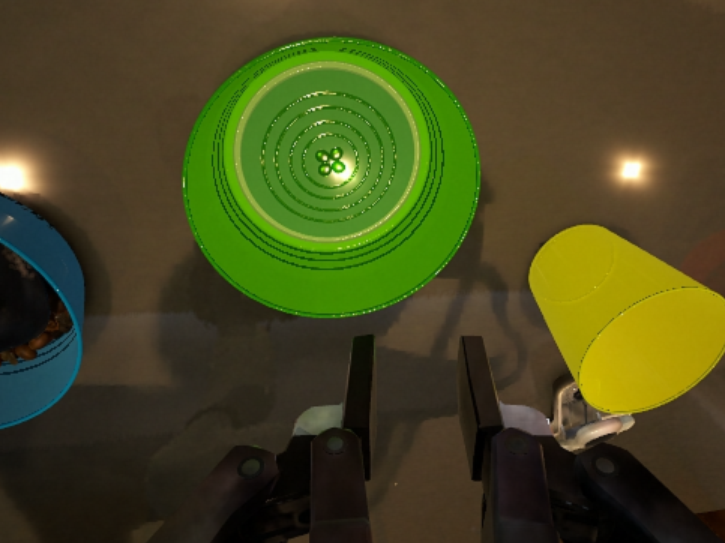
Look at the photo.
The camera sees the blue round bowl at (11,386) at a depth of 0.259m.
As far as I can tell, the spot at (356,411) is 0.127m from the camera.
The direct distance between the spot at (356,411) and the spot at (24,299) works out to 0.196m.
The estimated depth of the green bowl at (296,143) from the camera is 0.236m.
The 3D distance between the yellow-green cup at (676,332) and the blue round bowl at (11,386) comes to 0.340m.
Of the spot at (279,515) and the yellow-green cup at (676,332), the one in front from the camera's view is the spot at (279,515).
From the lens, the spot at (365,429) is about 0.123m away.
In the depth comparison of the spot at (2,251) and the spot at (635,507), the closer one is the spot at (635,507).
